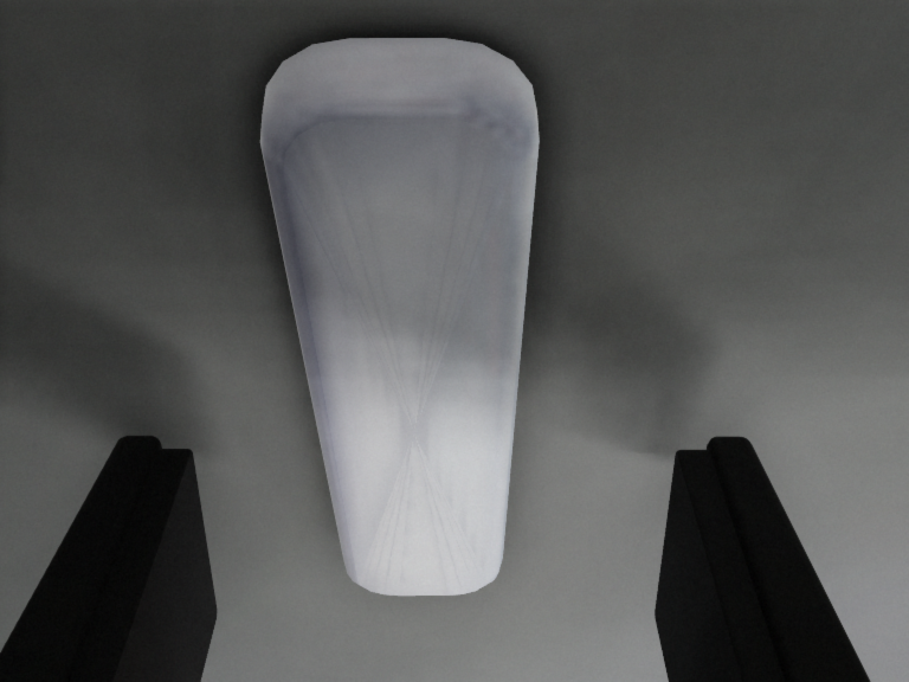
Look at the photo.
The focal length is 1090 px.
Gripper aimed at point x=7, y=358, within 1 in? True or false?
false

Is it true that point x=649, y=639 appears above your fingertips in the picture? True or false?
false

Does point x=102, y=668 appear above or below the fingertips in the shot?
below

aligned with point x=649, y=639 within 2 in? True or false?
false

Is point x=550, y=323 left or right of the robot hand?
right

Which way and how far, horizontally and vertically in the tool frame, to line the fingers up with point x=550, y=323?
0.4 in to the right / 0.8 in up

